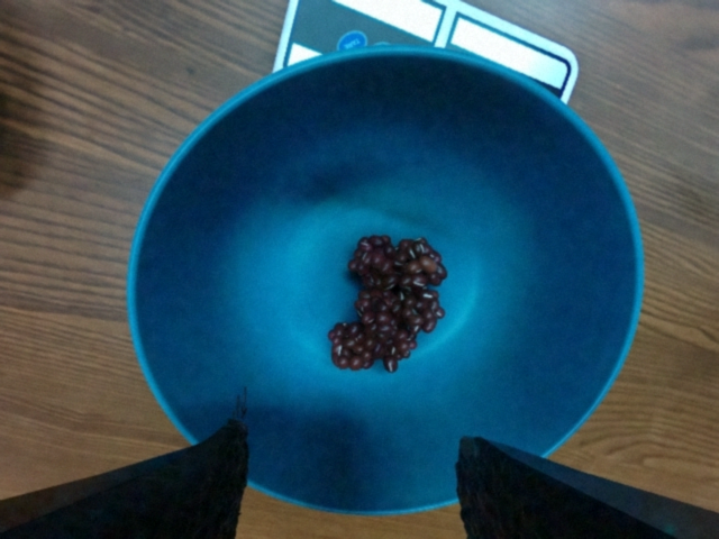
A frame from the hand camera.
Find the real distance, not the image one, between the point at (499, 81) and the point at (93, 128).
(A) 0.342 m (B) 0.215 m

B

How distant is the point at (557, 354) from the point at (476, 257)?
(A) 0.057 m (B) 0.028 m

A

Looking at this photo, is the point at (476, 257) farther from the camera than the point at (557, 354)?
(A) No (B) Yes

B

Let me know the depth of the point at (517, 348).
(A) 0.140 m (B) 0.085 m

A

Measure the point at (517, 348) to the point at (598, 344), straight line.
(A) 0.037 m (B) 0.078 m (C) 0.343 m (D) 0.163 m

A

